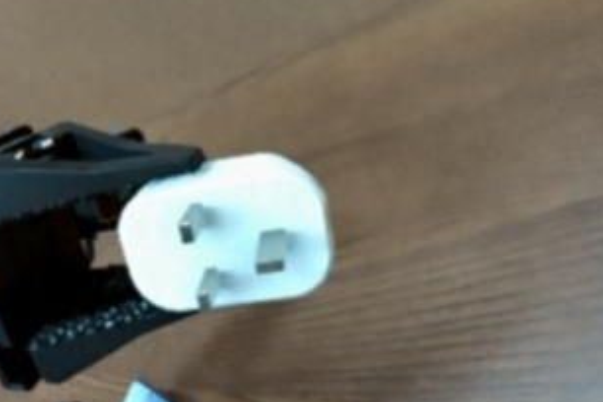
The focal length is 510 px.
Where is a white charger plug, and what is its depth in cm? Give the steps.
Location: (272, 217)
Endpoints: (124, 250), (330, 216)
Span in the image = √((330 - 124)² + (250 - 216)²) = 209 px
True span ≈ 6.8 cm
Distance = focal length × true span / span in the image = 510 × 6.8 / 209 = 16.6 cm
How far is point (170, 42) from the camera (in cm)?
55.9
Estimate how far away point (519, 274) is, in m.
0.266
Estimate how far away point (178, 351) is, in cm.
42.8
